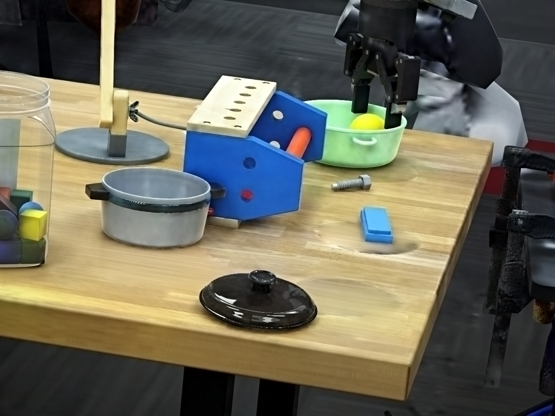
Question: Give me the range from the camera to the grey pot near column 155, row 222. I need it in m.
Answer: Approx. 2.4 m

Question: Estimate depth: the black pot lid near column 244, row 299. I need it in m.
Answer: Approx. 2.2 m

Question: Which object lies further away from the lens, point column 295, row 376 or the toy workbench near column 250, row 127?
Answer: The toy workbench near column 250, row 127

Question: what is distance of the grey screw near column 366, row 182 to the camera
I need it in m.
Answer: Approx. 2.7 m

